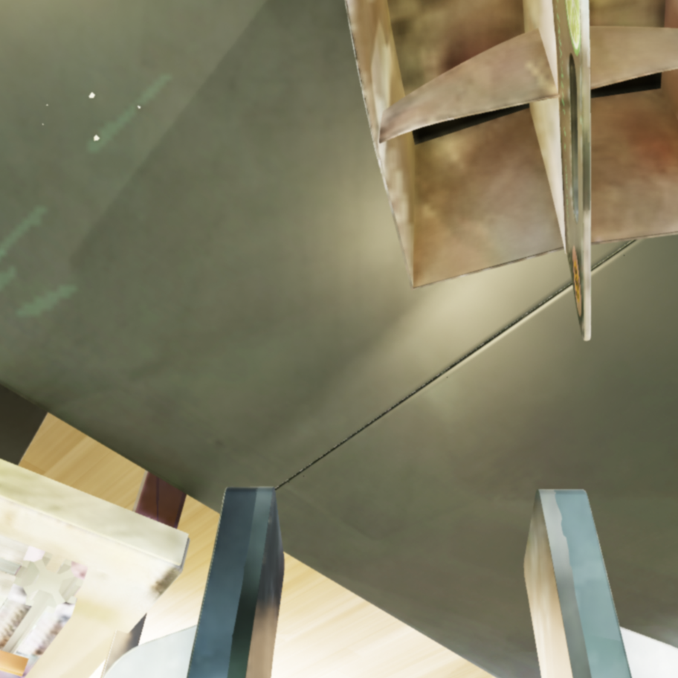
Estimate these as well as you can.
Can you tell how far the bottle carrier @ <499, 21> is from the camera?
Options: 23.3 centimeters | 33.8 centimeters
Answer: 33.8 centimeters
How far does pixel <525, 209> lie from the point of view of this shot?
Options: 30.0 centimeters | 50.1 centimeters
Answer: 30.0 centimeters
Which sits closer to the camera, pixel <524, 409> or pixel <73, 113>, in this frame?
Options: pixel <73, 113> | pixel <524, 409>
Answer: pixel <73, 113>
between pixel <97, 4> and pixel <649, 530> which is further from camera
Options: pixel <649, 530> | pixel <97, 4>
Answer: pixel <649, 530>
Give me the range from the camera to pixel <498, 527>.
Options: 480.1 centimeters | 54.3 centimeters | 232.2 centimeters | 112.3 centimeters
Answer: 54.3 centimeters
How far away does pixel <192, 277> sit from the point where this was shot?
Options: 43.1 centimeters | 28.2 centimeters
Answer: 43.1 centimeters
